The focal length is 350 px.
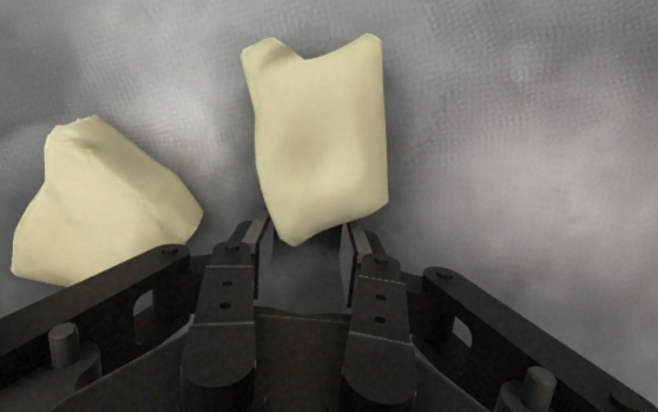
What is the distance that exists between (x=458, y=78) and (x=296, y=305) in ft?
0.414

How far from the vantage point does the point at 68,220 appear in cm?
12.2

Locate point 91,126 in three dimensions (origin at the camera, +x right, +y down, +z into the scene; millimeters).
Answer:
(-95, -32, 132)

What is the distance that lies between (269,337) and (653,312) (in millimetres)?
200

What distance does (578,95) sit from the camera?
150 mm

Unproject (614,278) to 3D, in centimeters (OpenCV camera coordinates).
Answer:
(13.3, 3.3, 17.7)

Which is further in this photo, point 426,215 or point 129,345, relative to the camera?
point 426,215

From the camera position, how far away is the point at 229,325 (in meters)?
0.066

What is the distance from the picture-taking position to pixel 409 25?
13.8 centimetres

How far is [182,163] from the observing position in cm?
15.2

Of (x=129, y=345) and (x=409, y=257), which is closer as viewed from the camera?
(x=129, y=345)

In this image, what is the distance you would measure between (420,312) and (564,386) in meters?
0.041

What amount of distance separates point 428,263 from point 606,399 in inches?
3.98

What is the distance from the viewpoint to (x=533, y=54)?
0.144 m

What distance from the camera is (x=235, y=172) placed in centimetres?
15.4

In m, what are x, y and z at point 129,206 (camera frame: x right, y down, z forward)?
(-0.072, 0.000, 0.122)

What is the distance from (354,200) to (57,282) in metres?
0.118

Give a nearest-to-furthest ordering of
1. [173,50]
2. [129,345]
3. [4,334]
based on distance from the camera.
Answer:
[4,334]
[129,345]
[173,50]

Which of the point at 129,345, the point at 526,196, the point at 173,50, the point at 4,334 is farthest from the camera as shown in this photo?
the point at 526,196

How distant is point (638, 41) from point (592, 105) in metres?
0.027

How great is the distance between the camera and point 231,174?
15.5 cm

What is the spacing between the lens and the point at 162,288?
0.104 metres

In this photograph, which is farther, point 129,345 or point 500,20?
point 500,20
